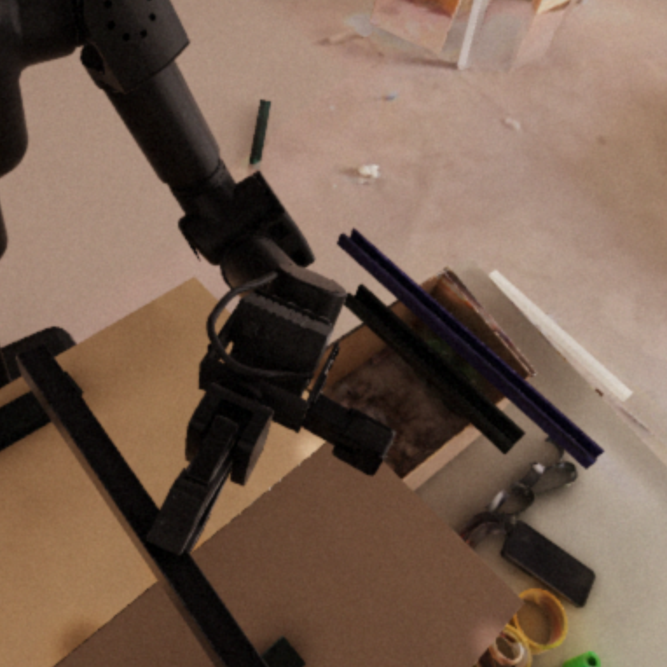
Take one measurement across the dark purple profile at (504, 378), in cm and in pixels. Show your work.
Actual size: about 51.8 cm
Edges: (341, 234), (596, 460)
Apparent size = sqrt((596 - 341)^2 + (460 - 234)^2) = 341 px
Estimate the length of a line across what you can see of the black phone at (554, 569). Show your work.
Actual size: about 15.3 cm
Edges: (508, 536), (589, 594)
Apparent size = sqrt((589 - 508)^2 + (594 - 536)^2) = 100 px
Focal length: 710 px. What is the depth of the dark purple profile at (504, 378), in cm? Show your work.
Distance = focal length * actual size / apparent size = 710 * 51.8 / 341 = 107.9 cm
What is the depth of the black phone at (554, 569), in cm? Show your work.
Distance = focal length * actual size / apparent size = 710 * 15.3 / 100 = 108.6 cm
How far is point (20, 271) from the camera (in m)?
2.084
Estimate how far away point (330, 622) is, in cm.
78.9
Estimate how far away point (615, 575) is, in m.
1.157
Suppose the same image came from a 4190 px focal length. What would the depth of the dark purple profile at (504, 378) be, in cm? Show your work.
Distance = focal length * actual size / apparent size = 4190 * 51.8 / 341 = 636.5 cm
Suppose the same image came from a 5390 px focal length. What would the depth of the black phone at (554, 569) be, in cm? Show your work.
Distance = focal length * actual size / apparent size = 5390 * 15.3 / 100 = 824.7 cm
